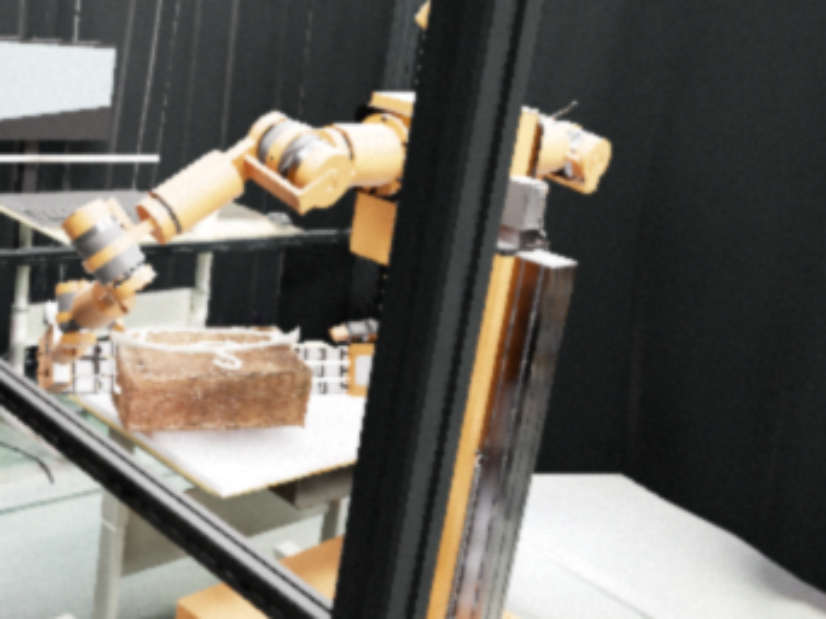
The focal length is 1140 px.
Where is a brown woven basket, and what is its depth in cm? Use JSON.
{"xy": [148, 373], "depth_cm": 222.1}
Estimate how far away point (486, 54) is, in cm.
90.5
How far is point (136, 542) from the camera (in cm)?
258.8
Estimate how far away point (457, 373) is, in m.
1.01
